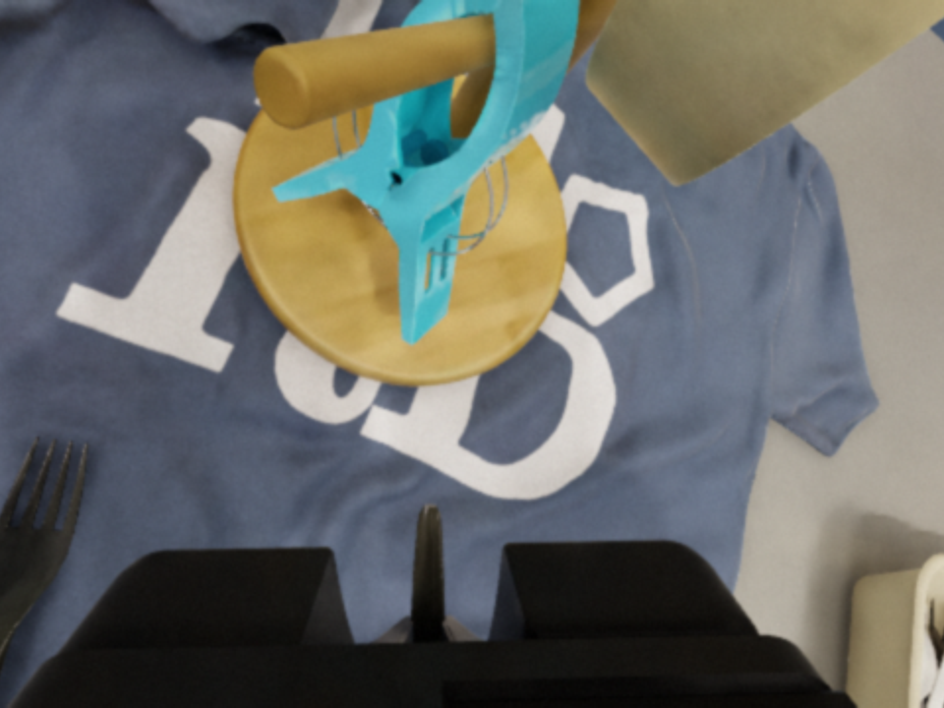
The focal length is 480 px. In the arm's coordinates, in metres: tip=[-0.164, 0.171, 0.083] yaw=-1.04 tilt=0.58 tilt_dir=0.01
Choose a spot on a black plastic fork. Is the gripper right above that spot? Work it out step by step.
Black plastic fork: at (20, 553)
Going straight down, the gripper lands at: (377, 563)
Gap right in the picture ≈ -0.127 m
Gap up in the picture ≈ 0.017 m
Picture right, in the arm's axes = (cos(yaw), sin(yaw)) = (cos(-1.04), sin(-1.04)) = (0.506, -0.862)
Picture up, in the arm's axes = (-sin(yaw), cos(yaw)) = (0.862, 0.506)
Move = gap right · picture right + gap up · picture up = -0.127 · (0.506, -0.862) + 0.017 · (0.862, 0.506) = (-0.050, 0.118) m
New position = tip + move = (-0.164, 0.171) + (-0.050, 0.118) = (-0.214, 0.289) m
Distance to move = √((-0.050)² + 0.118²) = 0.128 m
Lined up (within 0.02 m)? 0.128 ≥ 0.02, so no
